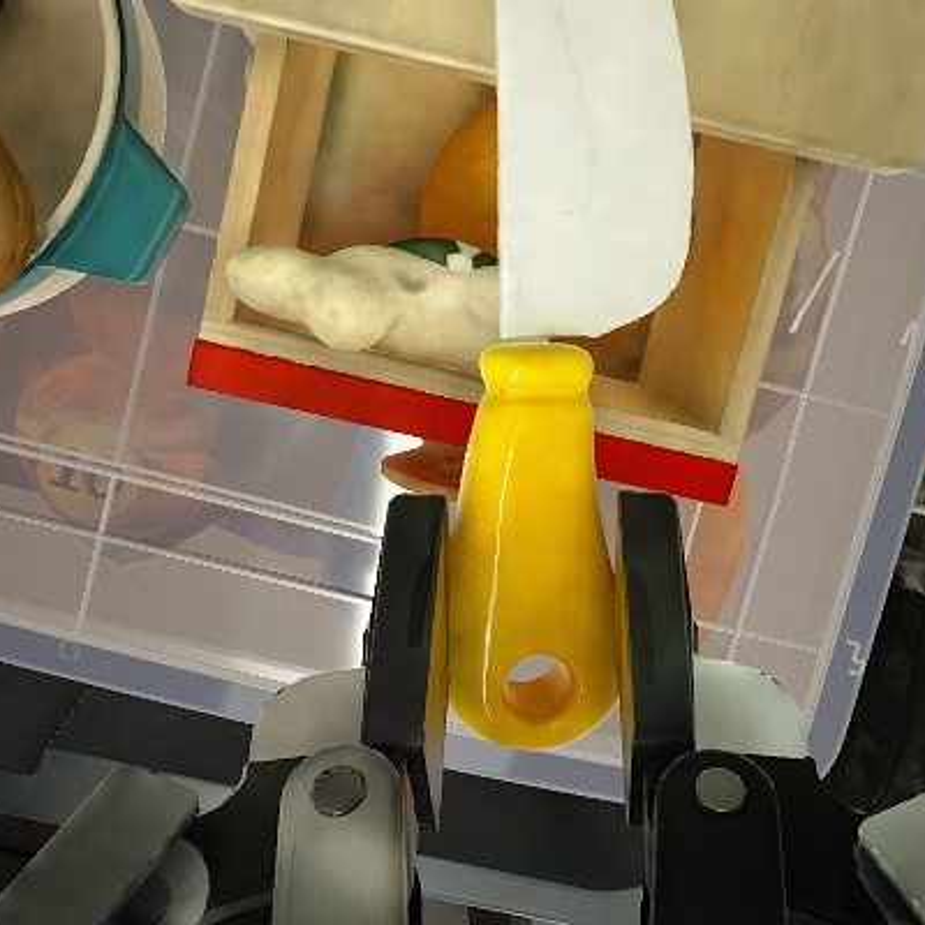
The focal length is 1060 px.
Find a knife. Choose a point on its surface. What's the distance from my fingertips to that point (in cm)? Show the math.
Where the fingertips would meet: at (532, 533), depth ~ 14.3 cm
Knife: at (620, 260), depth ~ 14.0 cm
Ahead = object depth - fingertip depth = 14.0 - 14.3 = -0.3 cm
Right of the fingertips ~ 1.2 cm
Down from the fingertips ~ -3.6 cm
Total distance = sqrt(ahead**2 + right**2 + down**2) = sqrt((-0.3)**2 + 1.2**2 + (-3.6)**2) = 3.8 cm
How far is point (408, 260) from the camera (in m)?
0.20
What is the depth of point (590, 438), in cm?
13.8
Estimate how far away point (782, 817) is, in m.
0.11
